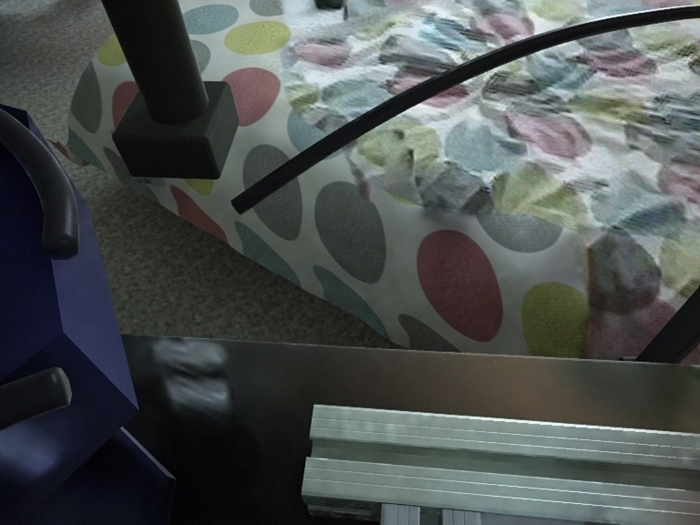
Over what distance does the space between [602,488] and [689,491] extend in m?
0.032

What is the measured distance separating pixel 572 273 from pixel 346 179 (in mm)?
368

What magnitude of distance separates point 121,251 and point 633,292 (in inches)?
43.98

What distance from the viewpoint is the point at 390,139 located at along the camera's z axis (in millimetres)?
850

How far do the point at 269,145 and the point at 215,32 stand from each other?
0.370m

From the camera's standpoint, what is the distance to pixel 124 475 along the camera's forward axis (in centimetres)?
16.0

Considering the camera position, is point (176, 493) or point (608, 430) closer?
point (608, 430)

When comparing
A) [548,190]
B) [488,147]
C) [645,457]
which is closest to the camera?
[645,457]

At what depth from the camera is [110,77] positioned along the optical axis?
1.063 m

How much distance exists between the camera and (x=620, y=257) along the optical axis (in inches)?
26.73

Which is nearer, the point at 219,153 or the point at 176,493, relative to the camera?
the point at 176,493

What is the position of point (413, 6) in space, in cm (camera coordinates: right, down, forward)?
(13.9, -56.0, 112.5)

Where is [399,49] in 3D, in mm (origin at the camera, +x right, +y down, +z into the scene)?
(98, -421, 1016)

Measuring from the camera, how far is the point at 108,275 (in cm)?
122.7

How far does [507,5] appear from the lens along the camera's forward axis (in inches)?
43.50

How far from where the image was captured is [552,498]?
0.196m

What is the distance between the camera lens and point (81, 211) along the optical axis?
11.8cm

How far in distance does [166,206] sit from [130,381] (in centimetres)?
101.7

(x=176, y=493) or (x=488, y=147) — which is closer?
(x=176, y=493)

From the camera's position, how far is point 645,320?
25.06 inches

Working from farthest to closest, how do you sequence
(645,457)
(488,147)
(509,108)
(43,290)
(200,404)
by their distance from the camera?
1. (509,108)
2. (488,147)
3. (200,404)
4. (645,457)
5. (43,290)

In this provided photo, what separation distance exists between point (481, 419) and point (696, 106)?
2.994ft

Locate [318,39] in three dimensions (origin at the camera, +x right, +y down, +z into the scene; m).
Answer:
(-0.065, -0.457, 1.053)
